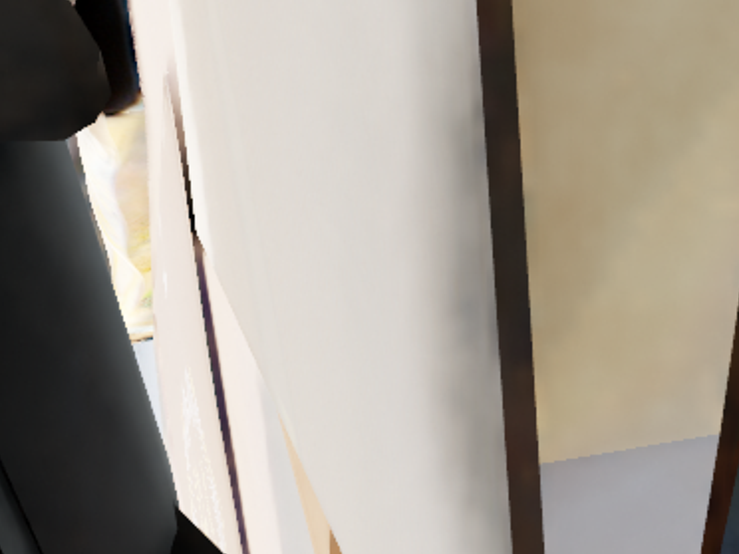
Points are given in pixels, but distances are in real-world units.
How far would I have to move to get from pixel (503,126) to pixel (267,163) in a straight line? Reply in plain English.
Between pixel (503,126) and pixel (267,163), the distance is 13 centimeters.
From the camera, how far is pixel (434,531)? Reply in plain English.
The estimated depth of pixel (434,531) from the camera is 15 centimeters.
At what distance from the camera does pixel (503,126) appear? Reply in plain English.
Looking through the camera, pixel (503,126) is about 11 centimeters away.
Judge whether pixel (267,163) lies more than 50 centimeters away from the camera. Write 1 for yes and 0 for no.
0
Please tell me whether pixel (243,237) or pixel (144,271) is farther from the camera. Reply in plain English.
Between pixel (144,271) and pixel (243,237), the one that lies farther from the camera is pixel (144,271).
